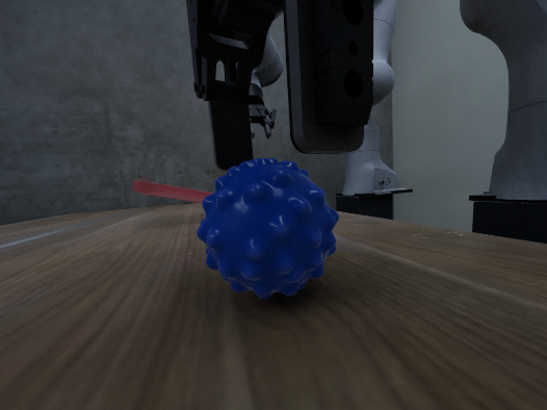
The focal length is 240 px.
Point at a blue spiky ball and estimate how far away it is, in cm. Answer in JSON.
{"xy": [274, 239], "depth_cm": 8.3}
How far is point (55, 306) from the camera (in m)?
0.118
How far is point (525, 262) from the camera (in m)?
0.131
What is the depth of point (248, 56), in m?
0.129
